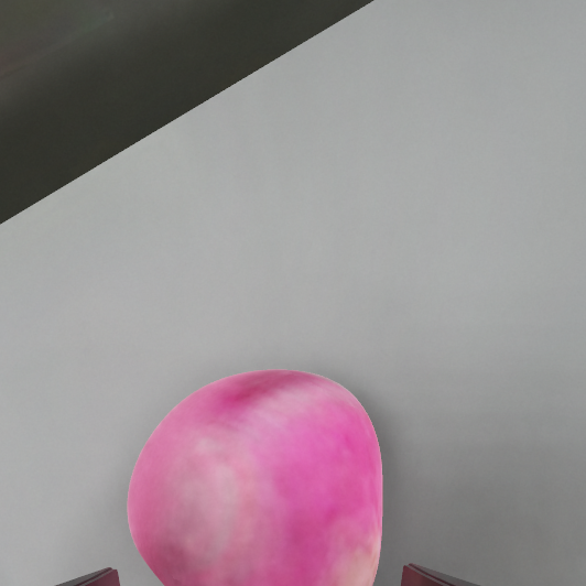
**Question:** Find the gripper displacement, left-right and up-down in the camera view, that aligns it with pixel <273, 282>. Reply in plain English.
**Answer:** I'd say 5mm right and 39mm up.

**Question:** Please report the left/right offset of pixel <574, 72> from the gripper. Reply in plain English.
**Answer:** From here, 133mm right.

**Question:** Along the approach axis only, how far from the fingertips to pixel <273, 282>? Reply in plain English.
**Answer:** 104mm more.

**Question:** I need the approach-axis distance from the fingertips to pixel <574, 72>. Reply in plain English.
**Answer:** 169mm more.

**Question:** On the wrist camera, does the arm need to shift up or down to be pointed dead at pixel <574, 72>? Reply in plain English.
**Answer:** Up from the camera's view.

